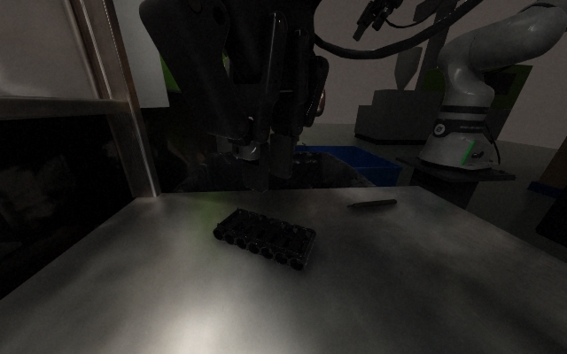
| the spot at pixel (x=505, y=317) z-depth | 186 millimeters |
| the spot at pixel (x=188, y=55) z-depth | 68 millimeters |
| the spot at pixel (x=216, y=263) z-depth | 237 millimeters |
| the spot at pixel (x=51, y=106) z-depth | 200 millimeters |
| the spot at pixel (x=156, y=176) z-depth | 394 millimeters |
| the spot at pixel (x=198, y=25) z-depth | 65 millimeters |
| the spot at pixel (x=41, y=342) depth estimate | 156 millimeters |
